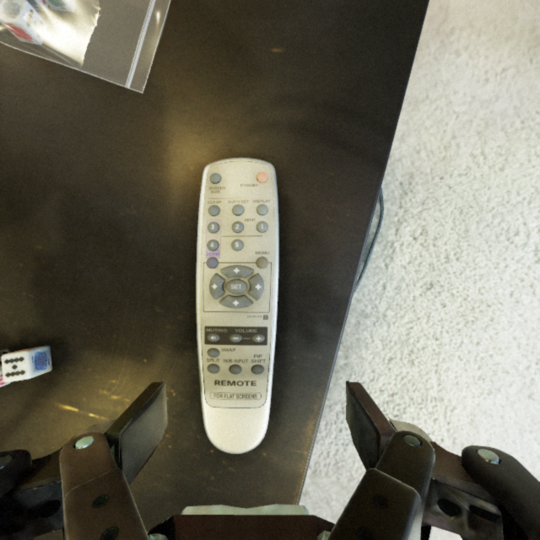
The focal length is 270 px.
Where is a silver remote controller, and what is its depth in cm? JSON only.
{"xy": [238, 228], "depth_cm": 15.1}
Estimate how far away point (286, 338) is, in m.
0.167
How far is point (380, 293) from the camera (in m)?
0.563
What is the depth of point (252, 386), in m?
0.142
